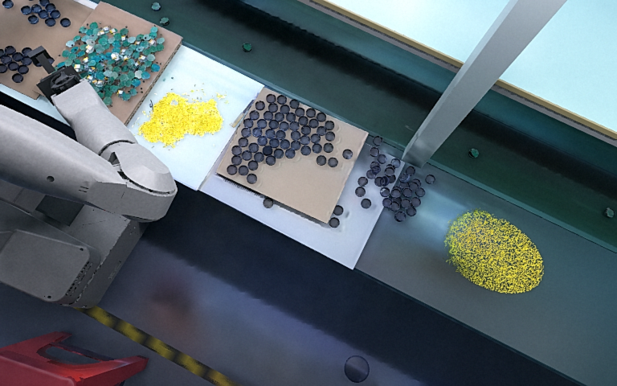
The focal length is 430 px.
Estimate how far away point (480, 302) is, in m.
1.208
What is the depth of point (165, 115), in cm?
130.1
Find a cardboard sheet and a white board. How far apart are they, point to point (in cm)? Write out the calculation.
Cardboard sheet: at (104, 11), depth ≈ 137.0 cm
White board: at (196, 166), depth ≈ 126.6 cm
Offset in the image plane ≈ 58.8 cm
Depth offset = 137.0 - 126.6 = 10.4 cm
Total distance = √(offset in the image plane² + depth offset²) = √(58.8² + 10.4²) = 59.7 cm
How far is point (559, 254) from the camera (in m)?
1.265
